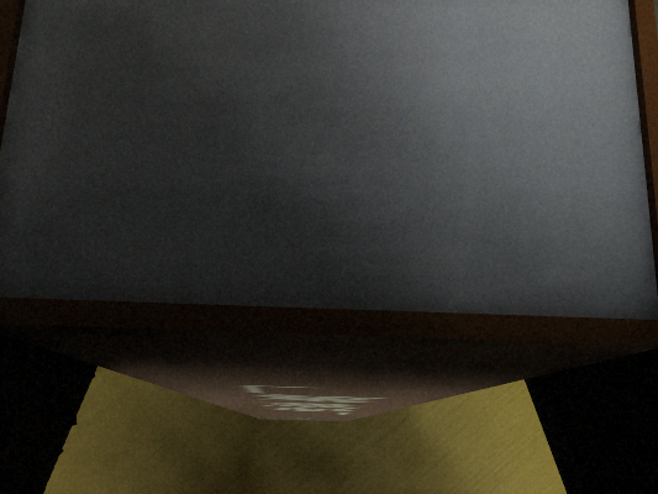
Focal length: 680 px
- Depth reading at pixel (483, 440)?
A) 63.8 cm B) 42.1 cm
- B)
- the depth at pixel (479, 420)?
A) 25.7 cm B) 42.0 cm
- B)
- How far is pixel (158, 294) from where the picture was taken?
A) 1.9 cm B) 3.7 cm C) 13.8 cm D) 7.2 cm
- B)
